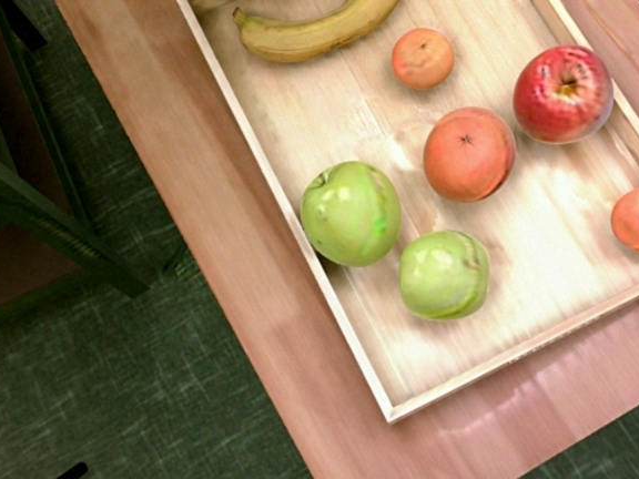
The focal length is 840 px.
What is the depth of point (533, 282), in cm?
68.0
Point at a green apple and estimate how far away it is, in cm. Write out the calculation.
Position in the image: (359, 214)
Edges: (316, 176), (389, 250)
Span in the image = sqrt((389 - 316)^2 + (250 - 176)^2) = 104 px
Actual span: about 8.3 cm
Distance = focal length * actual span / span in the image = 840 * 8.3 / 104 = 67.0 cm
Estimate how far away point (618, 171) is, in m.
0.698
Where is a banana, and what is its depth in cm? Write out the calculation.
Position in the image: (317, 38)
Edges: (239, 36), (378, 27)
Span in the image = sqrt((378 - 239)^2 + (36 - 27)^2) = 139 px
Actual span: about 12.2 cm
Distance = focal length * actual span / span in the image = 840 * 12.2 / 139 = 73.7 cm
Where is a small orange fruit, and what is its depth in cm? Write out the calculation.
Position in the image: (413, 52)
Edges: (400, 81), (445, 36)
Span in the image = sqrt((445 - 400)^2 + (81 - 36)^2) = 64 px
Actual span: about 5.2 cm
Distance = focal length * actual span / span in the image = 840 * 5.2 / 64 = 68.2 cm
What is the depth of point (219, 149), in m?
0.743
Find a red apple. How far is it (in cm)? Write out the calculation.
Position in the image: (564, 91)
Edges: (513, 94), (613, 94)
Span in the image = 613 - 513 = 100 px
Actual span: about 7.6 cm
Distance = focal length * actual span / span in the image = 840 * 7.6 / 100 = 63.8 cm
